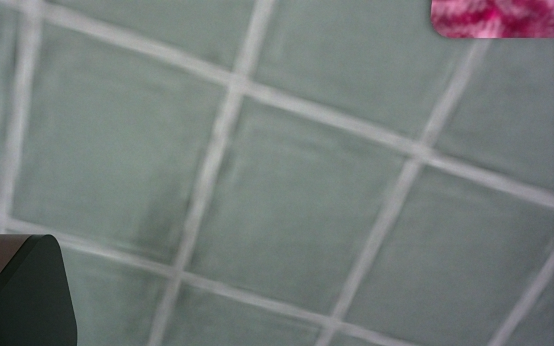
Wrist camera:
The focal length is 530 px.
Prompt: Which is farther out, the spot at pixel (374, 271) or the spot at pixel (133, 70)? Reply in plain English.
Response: For the spot at pixel (374, 271) versus the spot at pixel (133, 70), the deeper object is the spot at pixel (374, 271).

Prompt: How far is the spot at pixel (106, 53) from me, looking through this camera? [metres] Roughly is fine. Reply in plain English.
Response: Seen from the camera, the spot at pixel (106, 53) lies at a depth of 0.10m.

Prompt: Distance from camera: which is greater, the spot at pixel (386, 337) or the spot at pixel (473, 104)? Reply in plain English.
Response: Looking at the spot at pixel (386, 337) and the spot at pixel (473, 104), the one further back is the spot at pixel (386, 337).

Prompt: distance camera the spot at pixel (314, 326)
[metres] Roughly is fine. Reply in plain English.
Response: From the lens, the spot at pixel (314, 326) is about 0.13m away.

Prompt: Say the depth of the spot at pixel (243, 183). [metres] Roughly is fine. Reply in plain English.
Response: The spot at pixel (243, 183) has a depth from the camera of 0.11m.

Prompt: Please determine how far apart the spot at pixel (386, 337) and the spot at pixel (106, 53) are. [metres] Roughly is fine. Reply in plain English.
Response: From the spot at pixel (386, 337) to the spot at pixel (106, 53) it is 0.09m.

